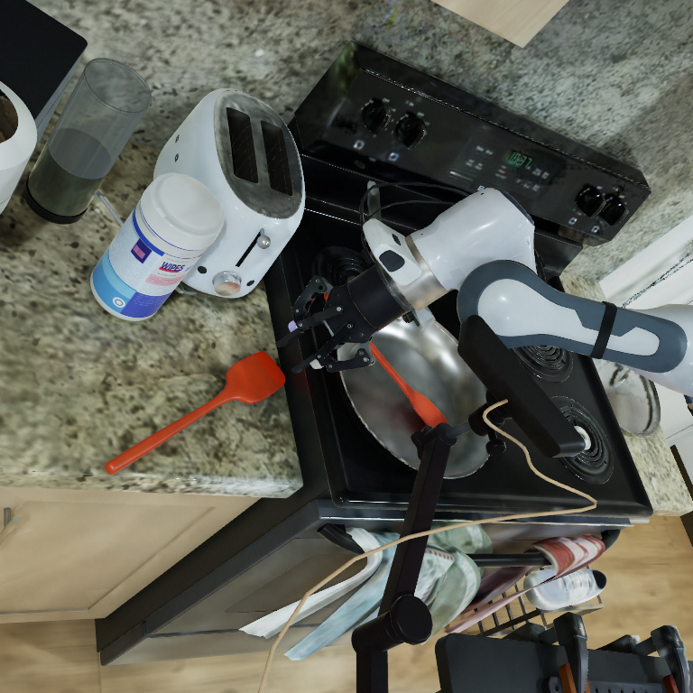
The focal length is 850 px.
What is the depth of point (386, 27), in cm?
129.2
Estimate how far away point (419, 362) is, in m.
1.410
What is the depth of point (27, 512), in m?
1.183
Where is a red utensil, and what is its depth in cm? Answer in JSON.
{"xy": [261, 380], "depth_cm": 126.4}
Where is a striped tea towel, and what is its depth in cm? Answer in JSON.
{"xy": [576, 557], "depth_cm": 148.7}
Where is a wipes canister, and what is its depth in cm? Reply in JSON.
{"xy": [136, 269], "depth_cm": 110.4}
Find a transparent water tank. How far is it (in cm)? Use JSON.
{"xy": [87, 146], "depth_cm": 109.4}
